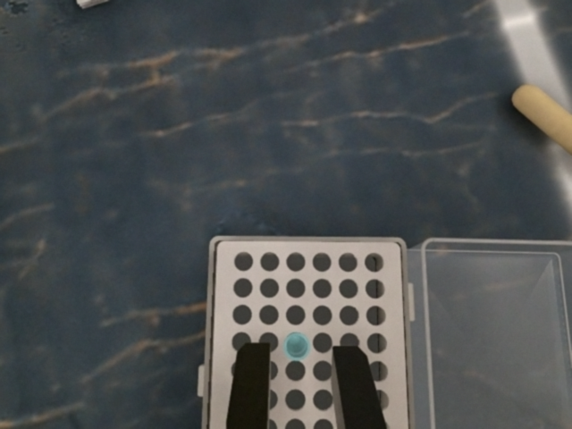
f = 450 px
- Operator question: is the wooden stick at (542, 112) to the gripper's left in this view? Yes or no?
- no
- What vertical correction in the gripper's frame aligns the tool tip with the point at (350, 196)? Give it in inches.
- up by 1.1 in
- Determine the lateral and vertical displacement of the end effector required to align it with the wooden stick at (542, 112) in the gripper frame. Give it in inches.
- right by 5.3 in, up by 2.8 in
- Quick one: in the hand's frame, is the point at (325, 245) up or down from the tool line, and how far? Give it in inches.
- up by 1.0 in
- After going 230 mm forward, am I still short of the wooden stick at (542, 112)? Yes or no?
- no
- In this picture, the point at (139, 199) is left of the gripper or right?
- left
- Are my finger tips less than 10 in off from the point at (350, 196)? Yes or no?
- yes
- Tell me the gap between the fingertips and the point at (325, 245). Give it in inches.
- 1.9 in
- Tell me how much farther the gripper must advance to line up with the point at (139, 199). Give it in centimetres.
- 10.6 cm
